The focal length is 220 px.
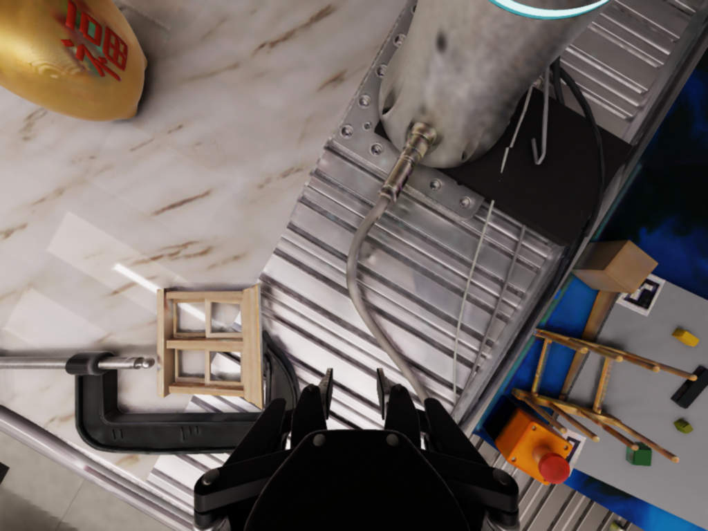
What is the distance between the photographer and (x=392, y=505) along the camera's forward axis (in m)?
0.07

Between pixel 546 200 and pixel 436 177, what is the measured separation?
140mm

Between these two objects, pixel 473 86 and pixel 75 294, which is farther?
pixel 75 294

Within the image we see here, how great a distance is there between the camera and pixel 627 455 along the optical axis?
0.40 metres

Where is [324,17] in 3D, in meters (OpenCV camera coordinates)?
(-0.040, -0.334, 0.292)

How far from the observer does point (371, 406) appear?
0.32m

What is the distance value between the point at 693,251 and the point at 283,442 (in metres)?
0.73

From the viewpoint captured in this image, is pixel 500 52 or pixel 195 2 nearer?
pixel 500 52

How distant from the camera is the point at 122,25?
9.73 inches

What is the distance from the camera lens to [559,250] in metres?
0.30

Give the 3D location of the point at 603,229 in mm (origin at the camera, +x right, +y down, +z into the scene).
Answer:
(457, -65, 397)

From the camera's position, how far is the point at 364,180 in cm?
30.0

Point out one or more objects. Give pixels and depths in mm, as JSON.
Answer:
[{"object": "orange emergency stop button", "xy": [546, 466], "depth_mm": 307}, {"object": "wooden rack", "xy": [609, 354], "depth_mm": 316}, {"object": "light brown block", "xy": [622, 260], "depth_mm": 339}]

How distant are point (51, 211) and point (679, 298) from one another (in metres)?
1.03

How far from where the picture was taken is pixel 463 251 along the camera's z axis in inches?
11.84

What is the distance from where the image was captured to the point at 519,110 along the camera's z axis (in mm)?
272

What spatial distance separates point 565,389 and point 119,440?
0.72 m

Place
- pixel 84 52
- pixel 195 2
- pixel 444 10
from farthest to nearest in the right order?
pixel 195 2 → pixel 84 52 → pixel 444 10
